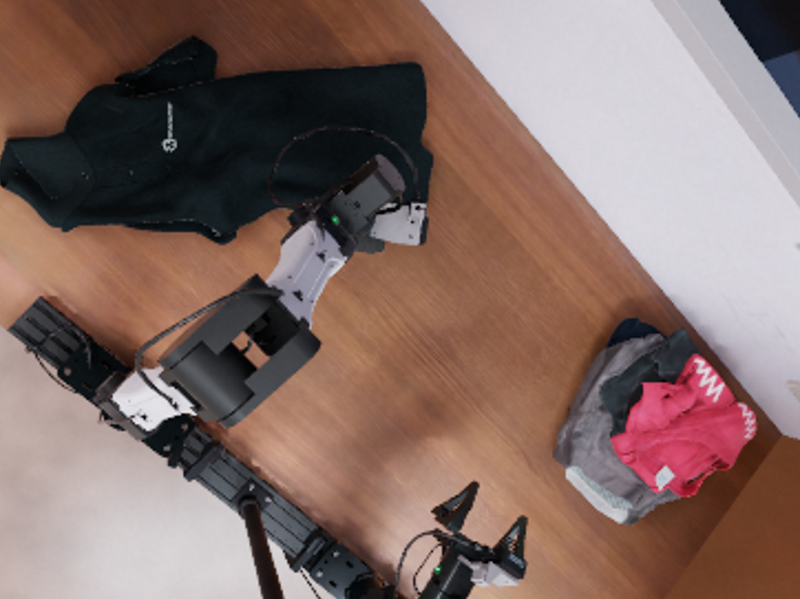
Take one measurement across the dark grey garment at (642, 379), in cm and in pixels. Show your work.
True size ≈ 19.7 cm
Edge pixels: (610, 411), (688, 335)
Size in pixels = √((688 - 610)² + (411 - 335)²) = 109 px
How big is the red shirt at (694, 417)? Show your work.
True size ≈ 21.7 cm
Edge pixels: (635, 472), (729, 387)
Size in pixels = √((729 - 635)² + (472 - 387)²) = 127 px
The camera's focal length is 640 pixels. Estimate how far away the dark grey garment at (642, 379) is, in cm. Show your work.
Distance from the camera = focal length · true size / size in pixels = 640 · 19.7 / 109 = 115.7 cm
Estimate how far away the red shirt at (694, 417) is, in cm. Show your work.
Distance from the camera = focal length · true size / size in pixels = 640 · 21.7 / 127 = 109.4 cm
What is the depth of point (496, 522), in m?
1.158
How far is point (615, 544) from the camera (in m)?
1.234
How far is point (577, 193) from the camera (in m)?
1.138
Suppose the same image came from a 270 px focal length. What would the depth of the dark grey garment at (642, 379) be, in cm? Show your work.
Distance from the camera = focal length · true size / size in pixels = 270 · 19.7 / 109 = 48.8 cm
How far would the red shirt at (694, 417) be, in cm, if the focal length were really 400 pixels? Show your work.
Distance from the camera = focal length · true size / size in pixels = 400 · 21.7 / 127 = 68.3 cm
